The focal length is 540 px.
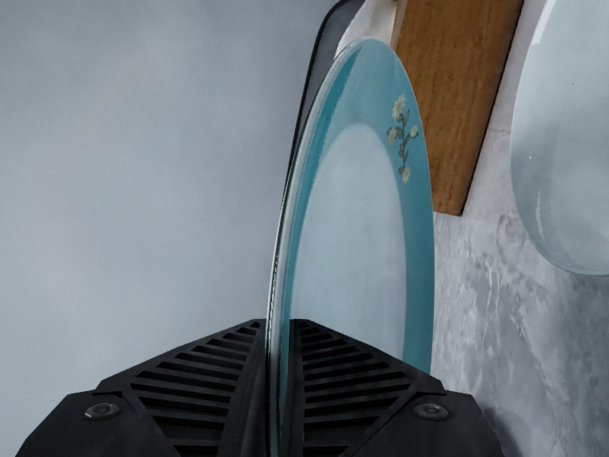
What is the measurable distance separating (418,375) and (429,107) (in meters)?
0.383

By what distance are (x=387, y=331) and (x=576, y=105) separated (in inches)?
5.29

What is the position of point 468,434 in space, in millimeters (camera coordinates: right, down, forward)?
(22, 28, 73)

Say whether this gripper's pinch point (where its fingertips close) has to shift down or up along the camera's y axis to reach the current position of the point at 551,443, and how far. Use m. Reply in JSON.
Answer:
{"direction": "down", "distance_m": 0.076}

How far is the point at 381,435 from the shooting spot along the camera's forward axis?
0.239 ft

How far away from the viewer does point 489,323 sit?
37.9 centimetres

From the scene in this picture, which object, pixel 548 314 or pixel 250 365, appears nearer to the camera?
pixel 250 365

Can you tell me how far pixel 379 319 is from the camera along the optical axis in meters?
0.220

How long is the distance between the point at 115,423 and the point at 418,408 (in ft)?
0.142

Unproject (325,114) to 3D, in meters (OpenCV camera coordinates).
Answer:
(0.005, -0.030, 0.142)

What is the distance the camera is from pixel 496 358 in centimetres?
36.0

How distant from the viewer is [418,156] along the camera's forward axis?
0.811 ft

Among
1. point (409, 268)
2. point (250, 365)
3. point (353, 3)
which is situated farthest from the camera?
point (353, 3)

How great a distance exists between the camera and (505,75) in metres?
0.434

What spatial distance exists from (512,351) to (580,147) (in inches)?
5.84

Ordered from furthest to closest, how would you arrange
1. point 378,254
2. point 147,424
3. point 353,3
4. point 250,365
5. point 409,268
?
point 353,3
point 409,268
point 378,254
point 250,365
point 147,424

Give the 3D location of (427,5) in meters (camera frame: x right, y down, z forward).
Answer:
(0.096, -0.174, 0.425)

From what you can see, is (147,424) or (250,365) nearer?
(147,424)

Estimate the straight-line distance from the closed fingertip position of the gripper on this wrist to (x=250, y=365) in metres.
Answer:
0.031

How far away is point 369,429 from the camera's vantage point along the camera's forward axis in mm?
74

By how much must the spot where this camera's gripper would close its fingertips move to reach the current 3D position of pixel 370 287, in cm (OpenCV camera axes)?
(3.1, -1.2, 8.0)

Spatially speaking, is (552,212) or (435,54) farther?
(435,54)

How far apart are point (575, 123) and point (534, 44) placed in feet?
0.137

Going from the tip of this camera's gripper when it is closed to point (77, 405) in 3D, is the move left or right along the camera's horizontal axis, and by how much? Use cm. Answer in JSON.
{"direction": "left", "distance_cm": 2.9}

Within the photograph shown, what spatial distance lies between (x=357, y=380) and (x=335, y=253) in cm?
7.9

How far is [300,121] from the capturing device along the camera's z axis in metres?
0.931

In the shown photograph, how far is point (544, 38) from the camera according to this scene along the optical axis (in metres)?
0.251
